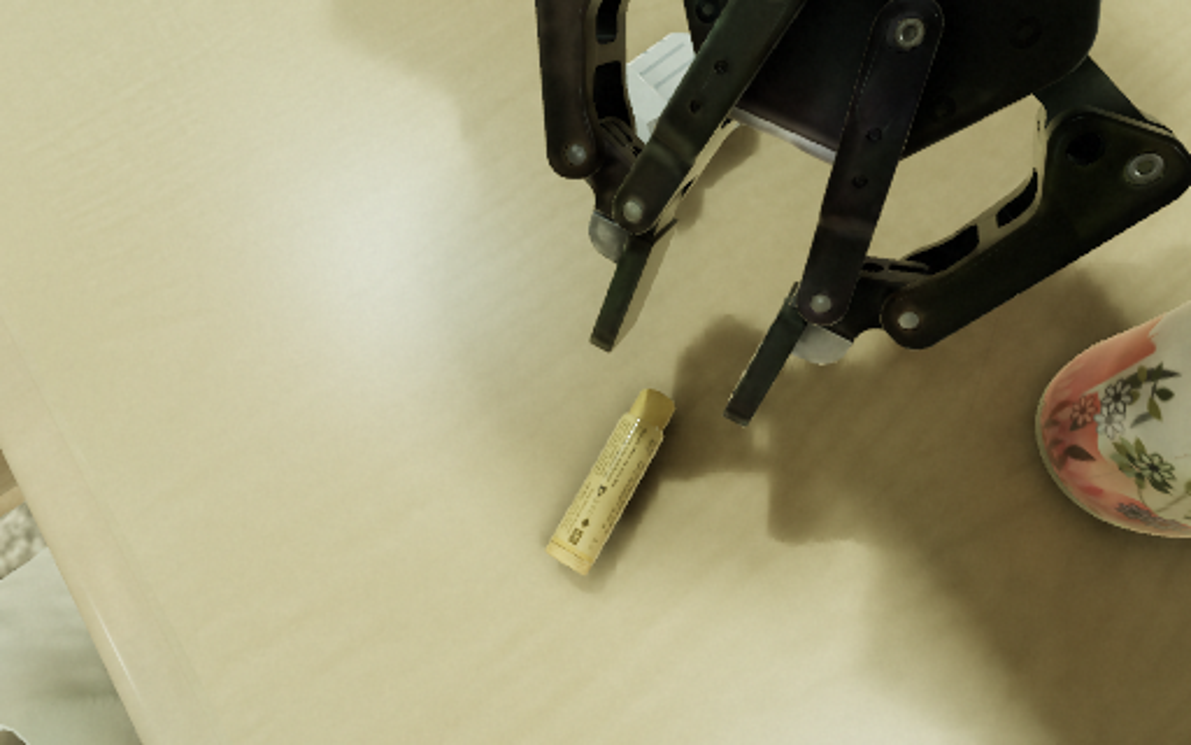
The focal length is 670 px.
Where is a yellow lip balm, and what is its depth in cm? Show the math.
Location: (619, 457)
Edges: (565, 562), (663, 393)
Apparent size = sqrt((663 - 565)^2 + (562 - 393)^2) = 195 px
Physical size: about 6.4 cm
Distance from the camera = focal length * physical size / apparent size = 670 * 6.4 / 195 = 22.0 cm
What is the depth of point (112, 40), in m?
0.30
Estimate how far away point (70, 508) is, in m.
0.24
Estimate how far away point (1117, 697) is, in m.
0.21
